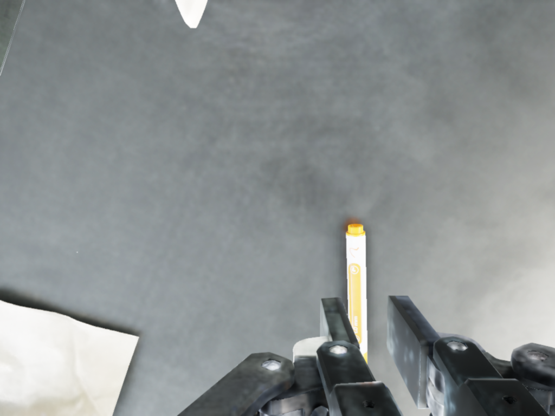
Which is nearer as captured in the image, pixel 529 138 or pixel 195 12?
pixel 195 12

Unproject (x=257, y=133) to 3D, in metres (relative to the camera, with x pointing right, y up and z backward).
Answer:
(-0.011, 0.040, -0.242)

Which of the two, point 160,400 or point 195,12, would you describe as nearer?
point 195,12

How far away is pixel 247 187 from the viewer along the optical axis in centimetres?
24.8

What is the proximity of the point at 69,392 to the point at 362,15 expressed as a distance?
0.27 metres

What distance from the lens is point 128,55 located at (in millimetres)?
233

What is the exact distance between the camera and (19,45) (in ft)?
0.76

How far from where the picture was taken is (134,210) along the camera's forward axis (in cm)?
25.1

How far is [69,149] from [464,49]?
0.21m

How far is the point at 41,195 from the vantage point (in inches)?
9.79

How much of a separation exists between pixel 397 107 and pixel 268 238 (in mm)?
99

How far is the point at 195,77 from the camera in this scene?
23.5 centimetres

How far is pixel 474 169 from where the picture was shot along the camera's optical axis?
24.6cm

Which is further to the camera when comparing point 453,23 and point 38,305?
point 38,305

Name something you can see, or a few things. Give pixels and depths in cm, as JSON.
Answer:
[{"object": "orange white marker", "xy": [358, 292], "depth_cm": 24.9}]

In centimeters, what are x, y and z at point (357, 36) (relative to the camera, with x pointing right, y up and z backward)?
(4.1, 8.8, -23.1)

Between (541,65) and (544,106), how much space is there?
0.02 meters

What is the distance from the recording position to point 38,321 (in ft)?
0.85
